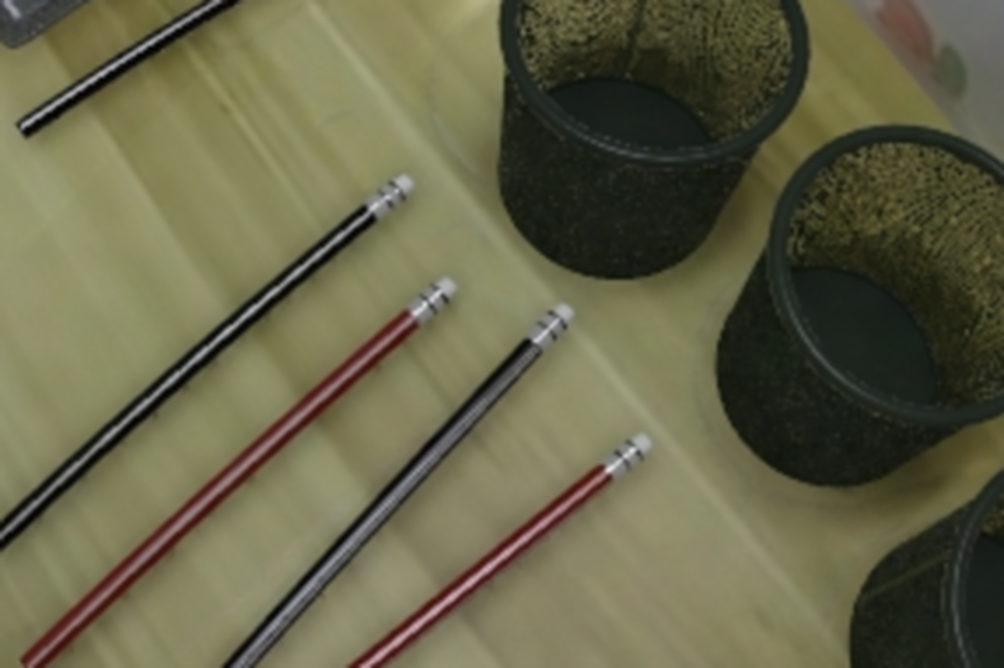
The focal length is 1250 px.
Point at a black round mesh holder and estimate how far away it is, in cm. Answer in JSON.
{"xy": [631, 127], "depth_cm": 43.1}
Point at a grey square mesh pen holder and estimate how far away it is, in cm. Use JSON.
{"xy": [29, 12], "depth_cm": 40.7}
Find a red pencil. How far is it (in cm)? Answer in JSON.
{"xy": [229, 477], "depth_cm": 37.1}
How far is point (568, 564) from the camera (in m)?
0.388
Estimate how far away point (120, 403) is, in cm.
37.9
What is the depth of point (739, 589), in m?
0.394
